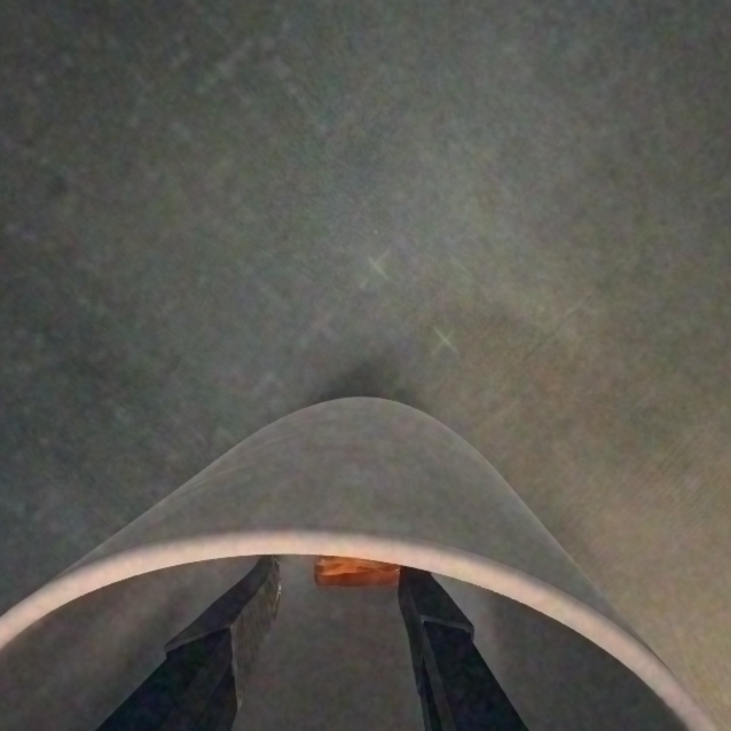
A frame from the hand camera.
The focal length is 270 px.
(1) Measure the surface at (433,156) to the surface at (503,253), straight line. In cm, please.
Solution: That's roughly 5.8cm.
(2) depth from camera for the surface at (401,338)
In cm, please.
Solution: The surface at (401,338) sits about 13.8cm away.
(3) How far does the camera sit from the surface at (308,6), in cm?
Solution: The depth is 10.9cm.
